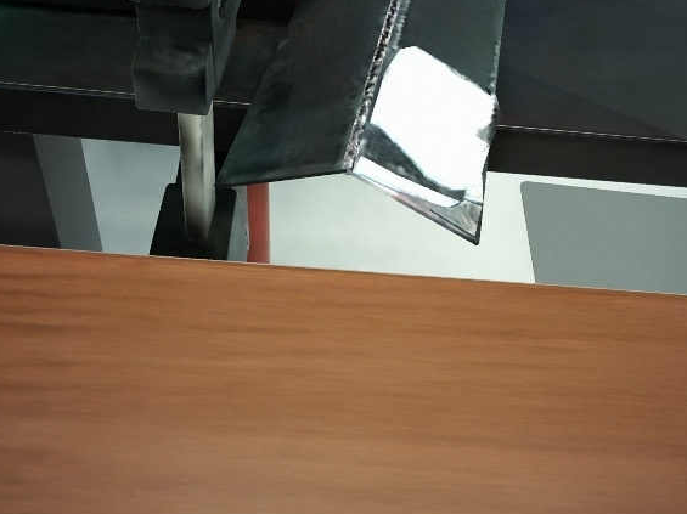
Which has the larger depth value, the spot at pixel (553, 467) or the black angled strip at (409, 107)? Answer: the black angled strip at (409, 107)
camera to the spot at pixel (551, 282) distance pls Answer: approximately 1.138 m
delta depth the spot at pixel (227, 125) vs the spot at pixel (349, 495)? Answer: approximately 0.112 m
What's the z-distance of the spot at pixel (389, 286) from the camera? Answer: approximately 0.113 m
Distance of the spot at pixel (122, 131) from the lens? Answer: approximately 0.204 m
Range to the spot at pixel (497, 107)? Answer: approximately 0.198 m
